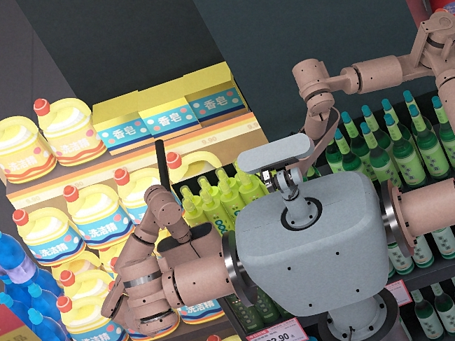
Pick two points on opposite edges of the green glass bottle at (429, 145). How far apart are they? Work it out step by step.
Physical size ≈ 5.1 cm
Edges: (420, 150), (439, 142)
Apparent size = √((439 - 420)² + (150 - 142)²) = 21 px
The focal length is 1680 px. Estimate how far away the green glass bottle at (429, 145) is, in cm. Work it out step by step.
Depth = focal length · physical size / apparent size = 1680 · 5.1 / 21 = 408.0 cm
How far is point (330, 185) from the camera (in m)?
3.469
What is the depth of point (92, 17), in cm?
437.6
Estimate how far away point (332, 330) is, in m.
3.682
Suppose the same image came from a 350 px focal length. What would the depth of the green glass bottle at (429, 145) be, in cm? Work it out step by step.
Depth = focal length · physical size / apparent size = 350 · 5.1 / 21 = 85.0 cm
